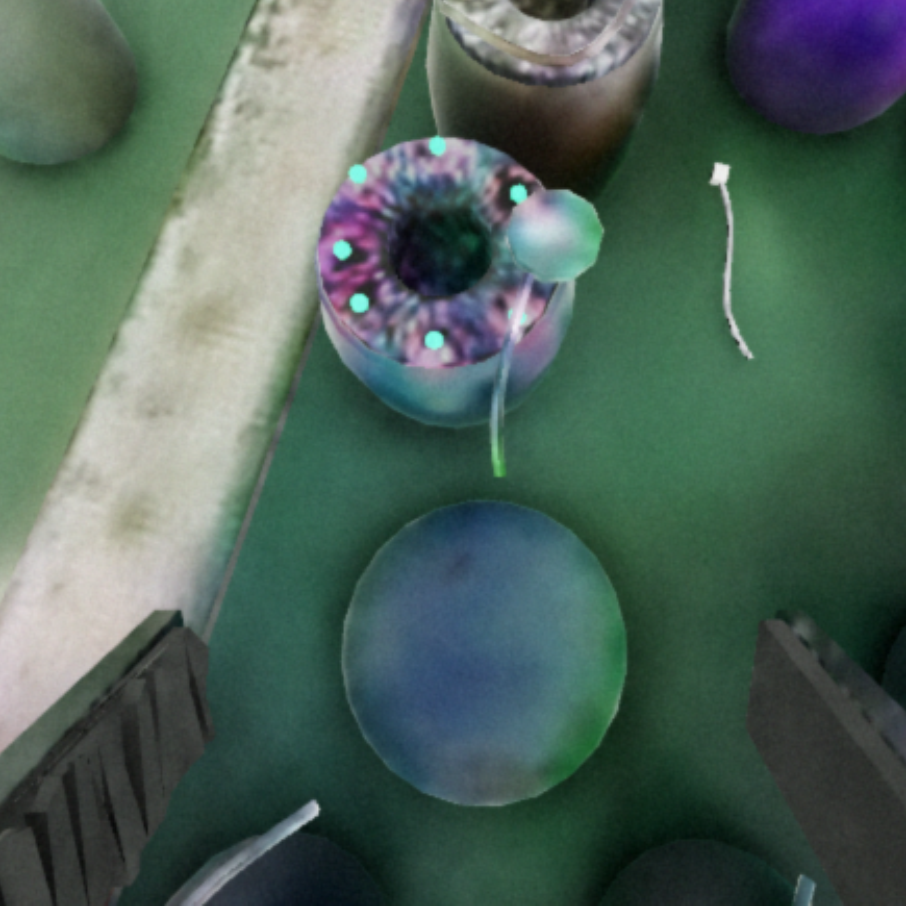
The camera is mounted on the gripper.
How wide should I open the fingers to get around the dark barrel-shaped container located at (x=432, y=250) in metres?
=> 0.047 m
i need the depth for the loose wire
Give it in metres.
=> 0.146 m
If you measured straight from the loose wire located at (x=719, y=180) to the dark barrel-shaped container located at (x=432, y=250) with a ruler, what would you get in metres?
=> 0.089 m
